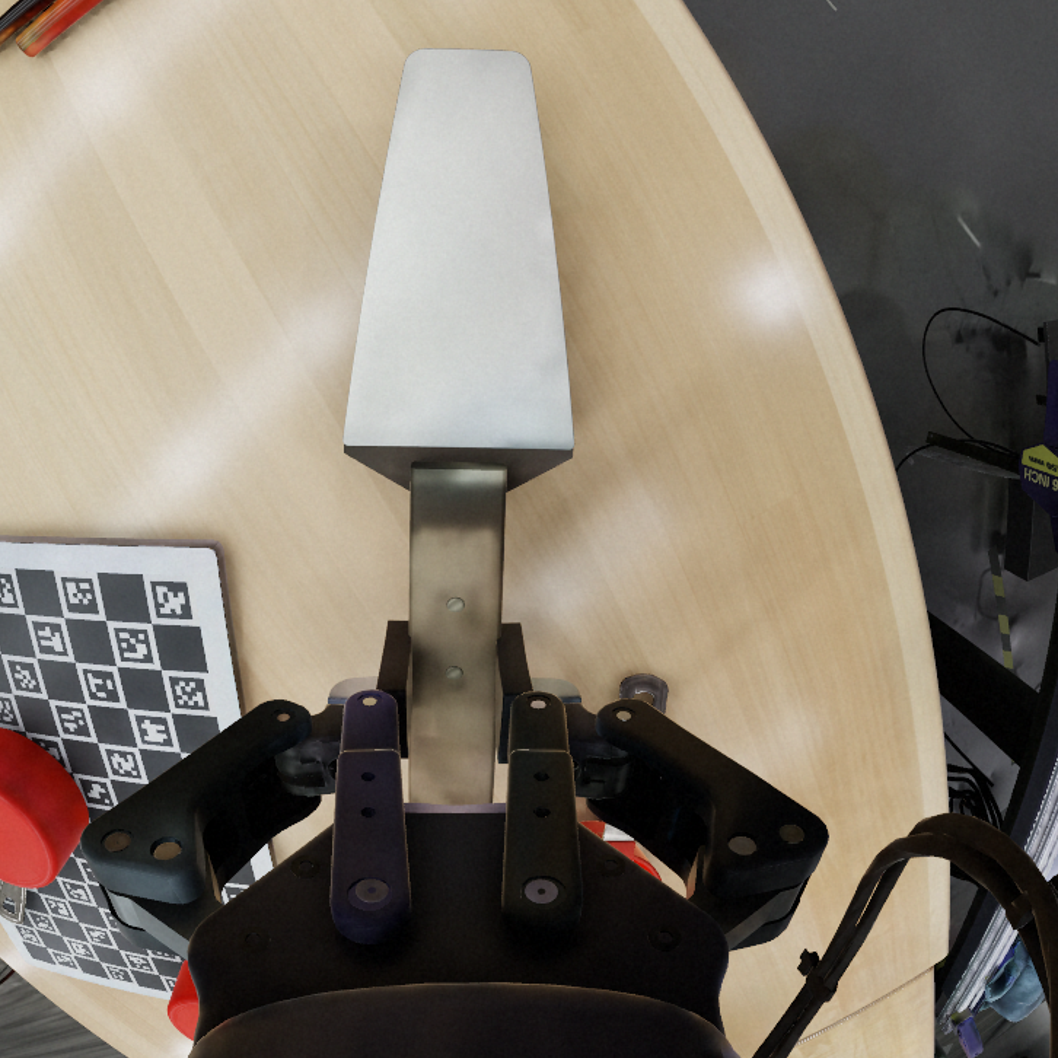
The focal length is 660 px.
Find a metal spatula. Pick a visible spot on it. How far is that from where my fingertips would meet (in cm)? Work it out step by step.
Where the fingertips would meet: at (453, 652), depth ≈ 18.6 cm
Metal spatula: at (445, 312), depth ≈ 15.8 cm
Ahead = object depth - fingertip depth = 15.8 - 18.6 = -2.8 cm
Right of the fingertips ≈ -0.2 cm
Down from the fingertips ≈ -9.0 cm
Distance = √(ahead² + right² + down²) = √((-2.8)² + (-0.2)² + (-9.0)²) = 9.4 cm
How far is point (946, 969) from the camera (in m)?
0.43
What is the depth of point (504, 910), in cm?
8.3
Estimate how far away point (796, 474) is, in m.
0.22
